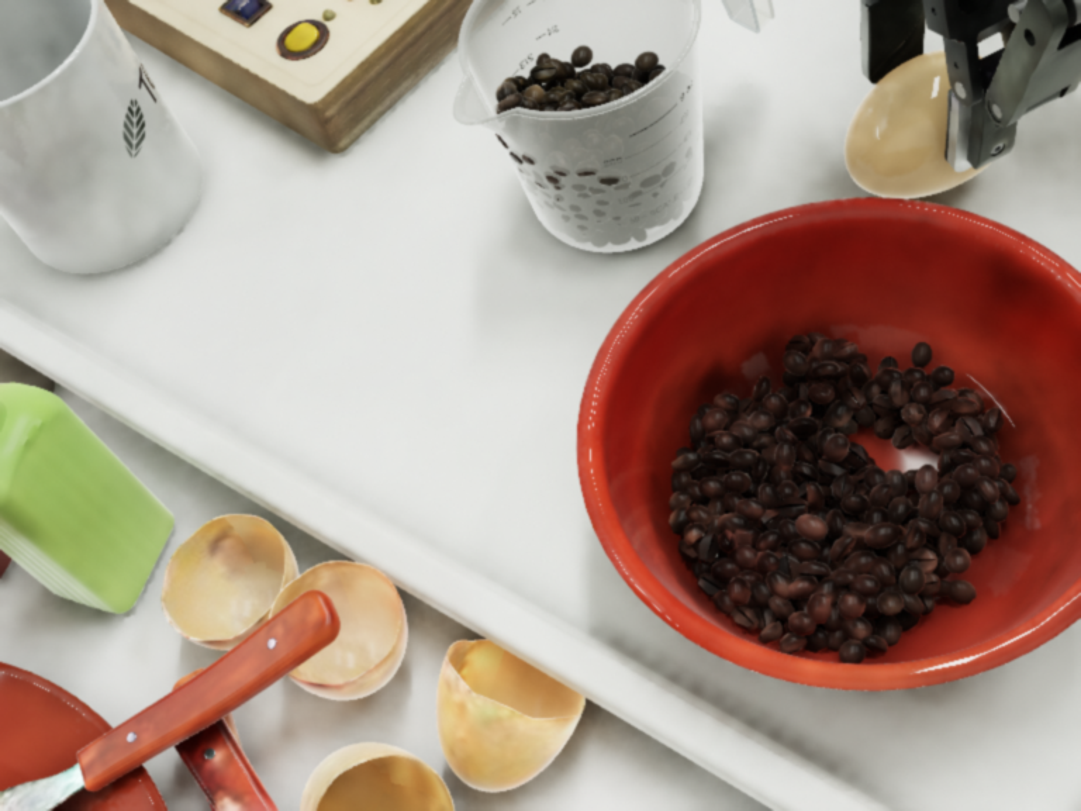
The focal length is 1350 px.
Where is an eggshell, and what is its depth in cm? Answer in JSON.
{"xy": [244, 582], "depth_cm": 47.0}
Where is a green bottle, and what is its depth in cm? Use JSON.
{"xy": [109, 535], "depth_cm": 46.0}
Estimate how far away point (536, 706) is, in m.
0.425
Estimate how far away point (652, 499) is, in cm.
43.1
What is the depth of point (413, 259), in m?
0.532
